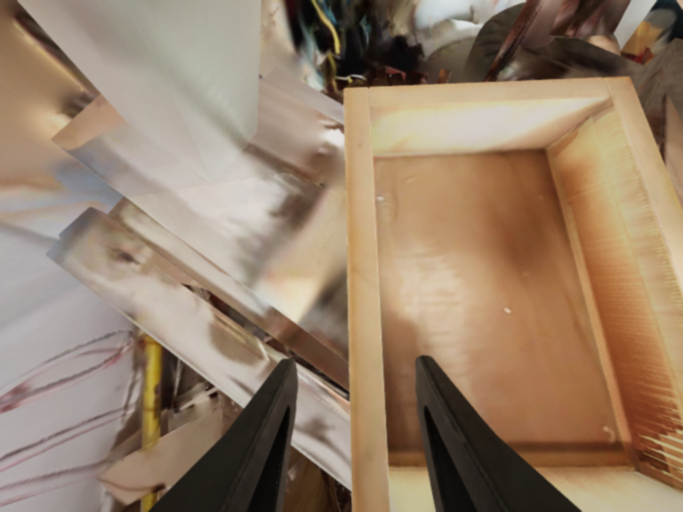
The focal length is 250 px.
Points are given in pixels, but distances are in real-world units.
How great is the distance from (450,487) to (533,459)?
87mm

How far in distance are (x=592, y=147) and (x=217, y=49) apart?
0.189m

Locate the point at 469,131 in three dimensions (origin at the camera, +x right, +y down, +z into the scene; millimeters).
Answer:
(76, -74, 151)

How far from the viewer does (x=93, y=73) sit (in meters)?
0.105

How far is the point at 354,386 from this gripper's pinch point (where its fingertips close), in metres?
0.009

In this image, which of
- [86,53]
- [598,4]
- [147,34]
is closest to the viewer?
[147,34]

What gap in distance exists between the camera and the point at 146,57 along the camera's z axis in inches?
2.63

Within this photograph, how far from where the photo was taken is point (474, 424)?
6.2cm

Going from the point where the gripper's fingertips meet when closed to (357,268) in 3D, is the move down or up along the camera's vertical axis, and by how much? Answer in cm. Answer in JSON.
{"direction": "up", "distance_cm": 3.7}

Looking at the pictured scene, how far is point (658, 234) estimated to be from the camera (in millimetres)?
111

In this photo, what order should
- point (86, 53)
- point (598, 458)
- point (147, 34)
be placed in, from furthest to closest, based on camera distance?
point (598, 458) > point (86, 53) > point (147, 34)

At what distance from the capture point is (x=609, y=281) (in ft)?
0.436

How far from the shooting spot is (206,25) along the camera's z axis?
0.247 ft

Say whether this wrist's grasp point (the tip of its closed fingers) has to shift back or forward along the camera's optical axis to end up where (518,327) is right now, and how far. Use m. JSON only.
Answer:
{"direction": "forward", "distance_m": 0.043}

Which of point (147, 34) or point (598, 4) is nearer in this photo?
point (147, 34)

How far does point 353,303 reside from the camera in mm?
107

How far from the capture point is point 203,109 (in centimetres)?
10.2

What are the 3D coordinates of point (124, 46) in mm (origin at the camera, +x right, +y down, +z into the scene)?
(-58, -56, 68)

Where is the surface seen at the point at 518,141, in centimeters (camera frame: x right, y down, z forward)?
(11.2, -7.2, 16.1)

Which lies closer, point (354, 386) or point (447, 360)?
point (354, 386)

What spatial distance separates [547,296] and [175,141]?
0.709 ft

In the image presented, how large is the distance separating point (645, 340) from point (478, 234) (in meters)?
0.086

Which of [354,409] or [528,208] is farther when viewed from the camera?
[528,208]

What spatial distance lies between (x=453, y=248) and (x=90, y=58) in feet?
0.595

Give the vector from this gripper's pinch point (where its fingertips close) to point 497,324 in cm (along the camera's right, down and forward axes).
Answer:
(8.1, -0.4, 4.4)

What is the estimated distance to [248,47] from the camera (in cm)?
10.2

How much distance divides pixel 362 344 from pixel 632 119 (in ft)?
0.565
